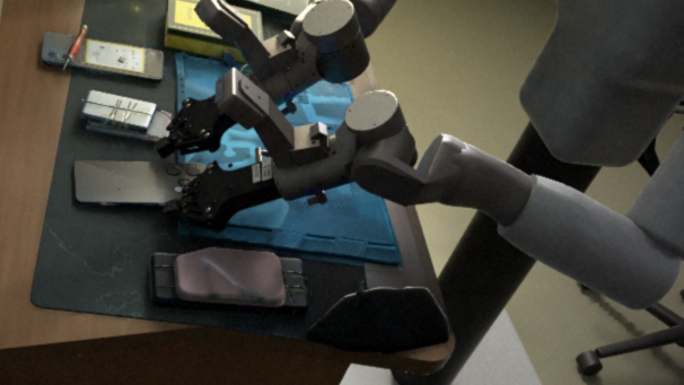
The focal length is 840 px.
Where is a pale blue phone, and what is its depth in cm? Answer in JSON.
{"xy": [145, 113], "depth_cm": 110.8}
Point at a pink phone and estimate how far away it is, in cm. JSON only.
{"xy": [228, 278], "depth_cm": 93.4}
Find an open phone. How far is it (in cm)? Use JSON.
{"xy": [95, 51], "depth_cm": 119.8}
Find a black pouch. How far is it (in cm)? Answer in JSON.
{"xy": [410, 311], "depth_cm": 99.3}
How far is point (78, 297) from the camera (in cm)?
89.5
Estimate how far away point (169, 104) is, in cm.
117.3
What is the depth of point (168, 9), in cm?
127.1
